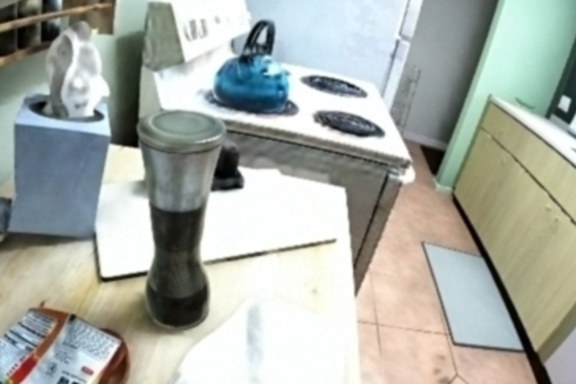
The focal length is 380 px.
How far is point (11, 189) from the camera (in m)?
0.45
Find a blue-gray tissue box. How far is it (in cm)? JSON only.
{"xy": [46, 189], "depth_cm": 34.6}
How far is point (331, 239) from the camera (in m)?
0.50
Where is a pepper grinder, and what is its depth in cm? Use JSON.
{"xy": [181, 302], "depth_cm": 32.0}
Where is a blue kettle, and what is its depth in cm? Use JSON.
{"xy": [243, 78], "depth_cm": 77.3}
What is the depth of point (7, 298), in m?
0.31
